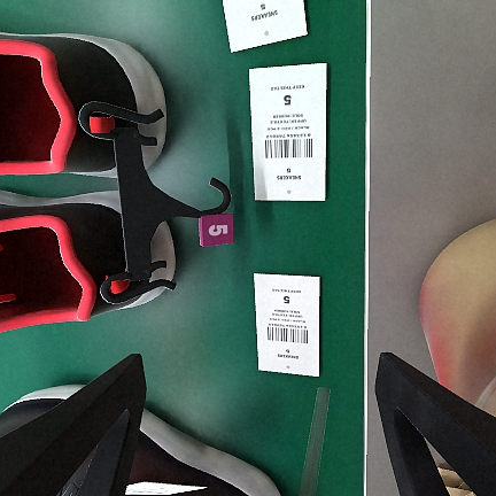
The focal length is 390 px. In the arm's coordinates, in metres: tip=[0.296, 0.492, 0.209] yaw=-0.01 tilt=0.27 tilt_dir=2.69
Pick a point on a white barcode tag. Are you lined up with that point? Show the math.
White barcode tag: at (292, 348)
Going straight down, the gripper lands at: (316, 224)
Gap right in the image: about -0.014 m
Gap up in the image: about -0.095 m
Image right, in the arm's axes = (cos(yaw), sin(yaw)) = (cos(-0.01), sin(-0.01)) = (1.000, -0.010)
Image up, in the arm's axes = (-sin(yaw), cos(yaw)) = (0.010, 1.000)
Move = gap right * image right + gap up * image up = -0.014 * (1.000, -0.010) + (-0.095) * (0.010, 1.000) = (-0.015, -0.095) m
Target = tip + move = (0.296, 0.492) + (-0.015, -0.095) = (0.281, 0.397) m
Length of the move = sqrt((-0.015)^2 + (-0.095)^2) = 0.096 m
Lined up (within 0.02 m)? 0.096 >= 0.02, so no
